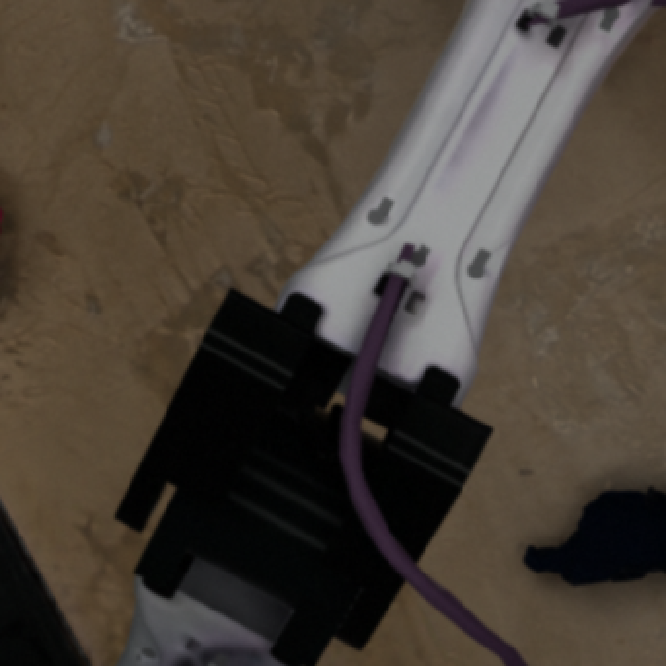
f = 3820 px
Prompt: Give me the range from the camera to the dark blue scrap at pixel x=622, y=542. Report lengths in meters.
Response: 1.52

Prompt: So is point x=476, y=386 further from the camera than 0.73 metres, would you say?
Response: Yep

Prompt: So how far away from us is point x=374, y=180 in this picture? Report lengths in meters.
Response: 1.17

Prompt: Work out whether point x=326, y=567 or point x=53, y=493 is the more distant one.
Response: point x=53, y=493

